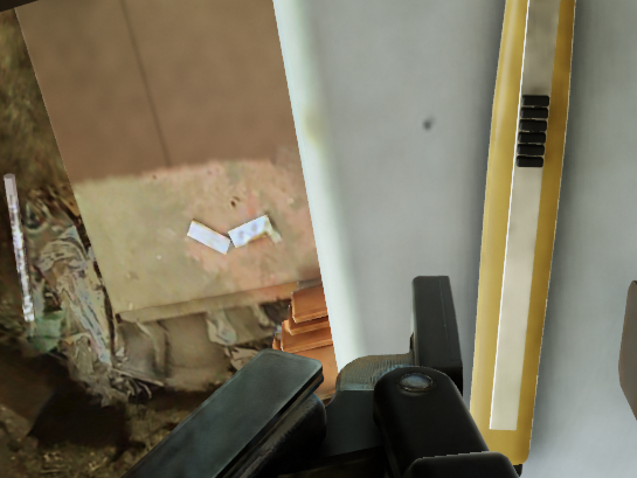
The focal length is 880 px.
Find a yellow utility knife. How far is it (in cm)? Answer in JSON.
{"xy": [513, 150], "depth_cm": 18.3}
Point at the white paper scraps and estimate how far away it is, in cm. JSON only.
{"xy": [241, 233], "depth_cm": 97.2}
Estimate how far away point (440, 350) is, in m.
0.134
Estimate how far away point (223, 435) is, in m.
0.103
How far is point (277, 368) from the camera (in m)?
0.117
